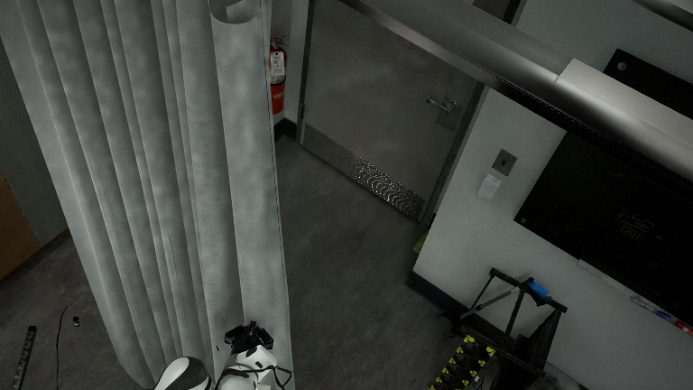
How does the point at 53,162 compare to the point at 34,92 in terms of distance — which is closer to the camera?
the point at 34,92

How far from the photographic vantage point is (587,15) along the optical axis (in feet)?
5.964

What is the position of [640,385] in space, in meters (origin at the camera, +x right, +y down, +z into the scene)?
(1.300, 0.841, 2.762)

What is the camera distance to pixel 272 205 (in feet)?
4.222

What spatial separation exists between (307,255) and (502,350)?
4.106 feet

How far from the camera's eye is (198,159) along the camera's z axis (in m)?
1.182

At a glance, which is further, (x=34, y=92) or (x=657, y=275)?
(x=657, y=275)

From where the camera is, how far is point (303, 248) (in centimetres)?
344.1

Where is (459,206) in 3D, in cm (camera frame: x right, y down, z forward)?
(49.2, 4.9, 270.8)

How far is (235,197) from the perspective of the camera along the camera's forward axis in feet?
3.833

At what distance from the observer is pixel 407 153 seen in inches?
130.00

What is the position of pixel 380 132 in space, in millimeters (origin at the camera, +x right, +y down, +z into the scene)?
(181, -335, 3328)

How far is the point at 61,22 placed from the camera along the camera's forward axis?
115.6cm

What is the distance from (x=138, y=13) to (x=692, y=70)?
147.8cm

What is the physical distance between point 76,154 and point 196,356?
0.926 metres

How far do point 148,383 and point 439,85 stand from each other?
6.217 ft

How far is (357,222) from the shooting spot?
3.584 m

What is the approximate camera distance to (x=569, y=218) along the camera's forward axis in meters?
2.314

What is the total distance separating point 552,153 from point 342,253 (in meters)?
1.528

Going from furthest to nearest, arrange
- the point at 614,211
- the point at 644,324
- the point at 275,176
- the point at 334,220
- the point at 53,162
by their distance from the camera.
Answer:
the point at 334,220
the point at 644,324
the point at 614,211
the point at 53,162
the point at 275,176

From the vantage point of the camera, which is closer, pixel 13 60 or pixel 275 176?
pixel 275 176

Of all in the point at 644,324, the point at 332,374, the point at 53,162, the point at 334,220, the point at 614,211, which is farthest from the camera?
the point at 334,220

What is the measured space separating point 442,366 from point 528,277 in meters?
0.720
